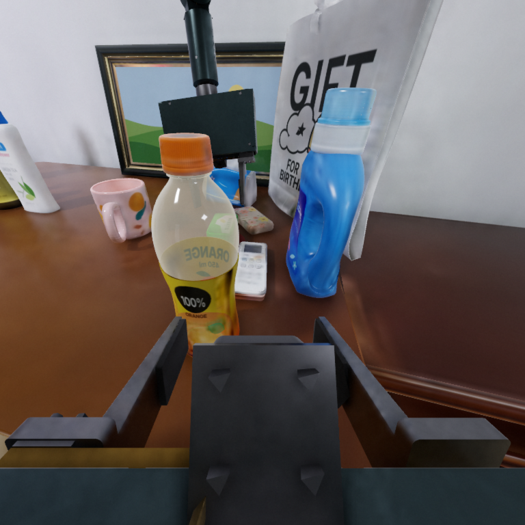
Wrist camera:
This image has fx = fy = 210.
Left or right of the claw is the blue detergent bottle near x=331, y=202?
My answer: right.
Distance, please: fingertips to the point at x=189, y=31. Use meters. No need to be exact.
Around 0.42 m to the point at x=189, y=31.
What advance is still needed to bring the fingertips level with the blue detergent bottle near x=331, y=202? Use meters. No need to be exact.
The blue detergent bottle near x=331, y=202: 0.12 m.
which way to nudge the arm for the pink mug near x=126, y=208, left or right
Left, as far as I can tell.
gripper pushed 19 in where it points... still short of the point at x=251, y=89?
no
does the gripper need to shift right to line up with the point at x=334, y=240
yes
